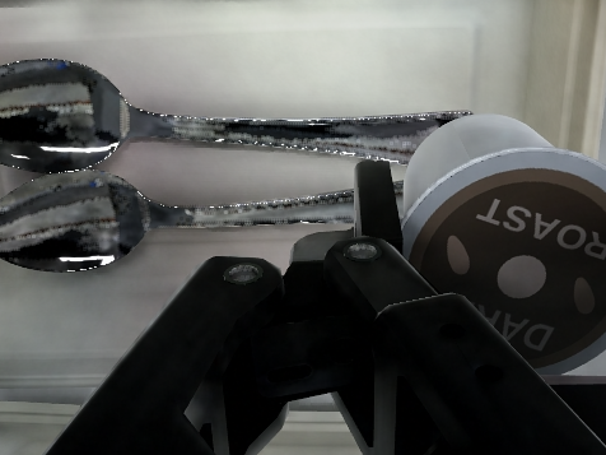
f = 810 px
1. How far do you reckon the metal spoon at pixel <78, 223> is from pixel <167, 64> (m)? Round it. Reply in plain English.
Roughly 0.07m in a straight line.
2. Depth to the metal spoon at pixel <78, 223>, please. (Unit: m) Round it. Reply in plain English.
The metal spoon at pixel <78, 223> sits about 0.28m away.
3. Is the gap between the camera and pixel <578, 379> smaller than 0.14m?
yes
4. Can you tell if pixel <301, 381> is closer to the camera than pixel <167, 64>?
yes
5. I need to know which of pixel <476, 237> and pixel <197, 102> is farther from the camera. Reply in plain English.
It would be pixel <197, 102>.
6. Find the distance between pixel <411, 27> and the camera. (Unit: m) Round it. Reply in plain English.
0.25m.
